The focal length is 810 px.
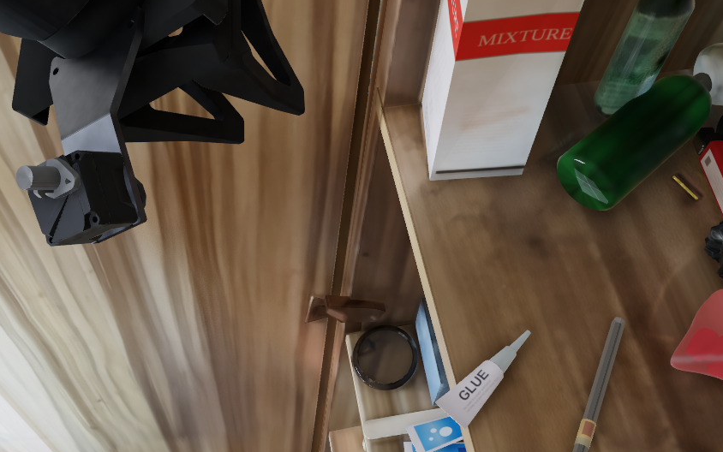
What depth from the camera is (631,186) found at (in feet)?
1.663

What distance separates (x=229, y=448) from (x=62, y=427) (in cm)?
26.9

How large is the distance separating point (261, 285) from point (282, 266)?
0.042 meters

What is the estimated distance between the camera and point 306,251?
0.722m

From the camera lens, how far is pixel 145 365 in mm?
915

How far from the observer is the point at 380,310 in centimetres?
83.3

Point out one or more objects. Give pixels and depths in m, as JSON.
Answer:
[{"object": "small white glue tube", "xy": [477, 387], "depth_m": 0.442}, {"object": "pen", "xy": [610, 347], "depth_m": 0.465}, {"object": "red lighter", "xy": [722, 169], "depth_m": 0.526}, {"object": "green bottle", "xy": [624, 69], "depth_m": 0.525}, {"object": "round black mirror", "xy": [389, 354], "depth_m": 0.876}]

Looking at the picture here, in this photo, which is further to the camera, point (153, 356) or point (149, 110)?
point (153, 356)

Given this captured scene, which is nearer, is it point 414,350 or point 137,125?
point 137,125

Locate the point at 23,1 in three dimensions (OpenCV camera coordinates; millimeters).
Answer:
(-110, -73, 261)

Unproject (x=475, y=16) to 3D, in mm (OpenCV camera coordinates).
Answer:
(57, -104, 406)

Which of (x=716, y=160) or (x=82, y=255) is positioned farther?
(x=82, y=255)

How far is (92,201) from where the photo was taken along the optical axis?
250 millimetres

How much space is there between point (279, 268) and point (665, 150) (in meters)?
0.362

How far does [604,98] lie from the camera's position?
1.815 ft

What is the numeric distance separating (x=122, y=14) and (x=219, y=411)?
2.850ft

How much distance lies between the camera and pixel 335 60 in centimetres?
51.1

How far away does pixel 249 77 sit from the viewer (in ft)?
1.025
